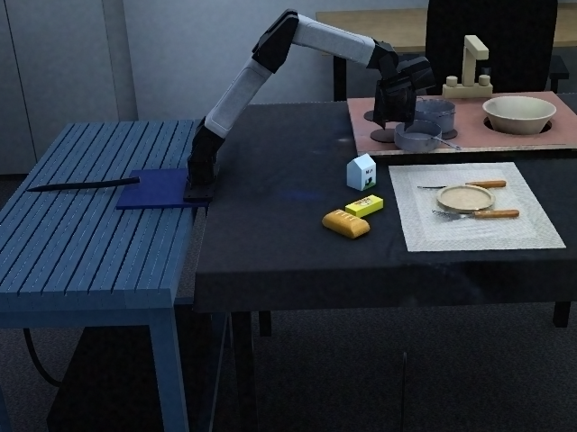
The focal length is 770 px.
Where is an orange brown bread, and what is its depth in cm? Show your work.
Location: (341, 220)
Opposite edges: (325, 215), (366, 232)
Size in pixels = sqrt((366 - 325)^2 + (232 - 215)^2) = 44 px
Actual size: about 9.6 cm
Depth = focal length * actual size / size in pixels = 770 * 9.6 / 44 = 168.0 cm
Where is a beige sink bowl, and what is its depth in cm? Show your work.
Location: (506, 118)
Opposite edges: (487, 115), (552, 115)
Size in pixels = 552 - 487 = 65 px
Actual size: about 15.9 cm
Depth = focal length * actual size / size in pixels = 770 * 15.9 / 65 = 188.4 cm
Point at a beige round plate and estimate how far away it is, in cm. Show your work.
Location: (481, 202)
Opposite edges: (436, 198), (495, 198)
Size in pixels = 495 - 436 = 59 px
Actual size: about 13.0 cm
Depth = focal length * actual size / size in pixels = 770 * 13.0 / 59 = 169.7 cm
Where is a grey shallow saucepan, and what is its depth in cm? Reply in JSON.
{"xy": [414, 136], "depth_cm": 196.0}
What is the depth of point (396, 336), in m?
2.653
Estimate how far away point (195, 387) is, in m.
2.023
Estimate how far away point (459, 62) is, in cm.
290.0
